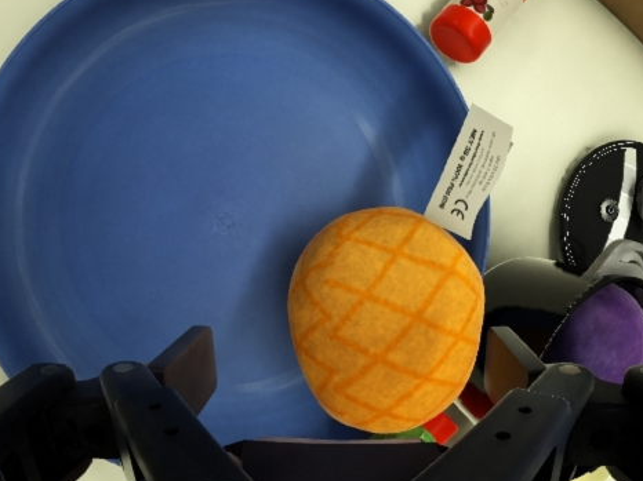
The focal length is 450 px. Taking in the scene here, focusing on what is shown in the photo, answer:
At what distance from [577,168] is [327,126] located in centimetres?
16.4

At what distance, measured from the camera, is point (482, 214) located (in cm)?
20.7

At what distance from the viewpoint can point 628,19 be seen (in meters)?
0.249

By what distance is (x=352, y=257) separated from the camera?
0.534 ft

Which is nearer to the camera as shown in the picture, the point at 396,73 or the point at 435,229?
the point at 435,229

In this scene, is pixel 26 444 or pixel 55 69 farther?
pixel 55 69

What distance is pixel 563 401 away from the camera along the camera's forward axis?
64mm

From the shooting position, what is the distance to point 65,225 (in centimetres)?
19.3

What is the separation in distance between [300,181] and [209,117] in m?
0.054

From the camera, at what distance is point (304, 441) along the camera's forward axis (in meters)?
0.072

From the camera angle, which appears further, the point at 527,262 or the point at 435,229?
the point at 527,262

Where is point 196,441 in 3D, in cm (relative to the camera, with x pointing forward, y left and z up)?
(5.9, 1.9, -2.9)

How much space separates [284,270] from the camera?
0.720 feet

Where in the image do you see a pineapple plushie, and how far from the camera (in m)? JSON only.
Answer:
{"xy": [416, 288], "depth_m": 0.155}

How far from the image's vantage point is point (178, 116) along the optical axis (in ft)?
0.653

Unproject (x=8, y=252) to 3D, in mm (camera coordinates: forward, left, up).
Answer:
(181, 152, -7)

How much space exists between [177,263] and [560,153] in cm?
23.8

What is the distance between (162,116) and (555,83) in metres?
0.237
